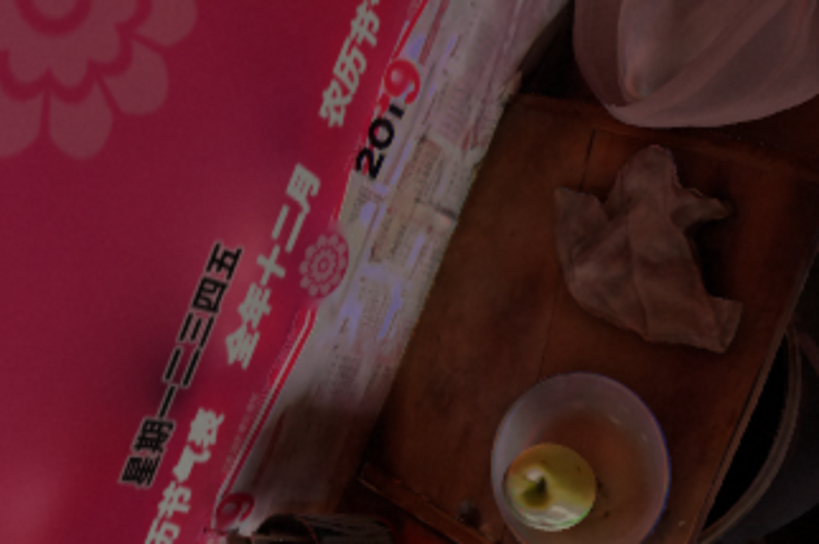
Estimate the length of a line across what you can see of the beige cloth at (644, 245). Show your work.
Actual span ~ 20.0 cm
Endpoints: (630, 157), (660, 343)
Span in the image = sqrt((660 - 630)**2 + (343 - 157)**2) = 188 px
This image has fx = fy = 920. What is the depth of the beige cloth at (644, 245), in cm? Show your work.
Depth = focal length * actual span / span in the image = 920 * 20.0 / 188 = 97.9 cm
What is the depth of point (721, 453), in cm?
90.1
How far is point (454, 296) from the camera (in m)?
1.121
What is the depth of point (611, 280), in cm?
96.7
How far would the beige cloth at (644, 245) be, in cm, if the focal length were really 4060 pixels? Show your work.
Depth = focal length * actual span / span in the image = 4060 * 20.0 / 188 = 431.9 cm
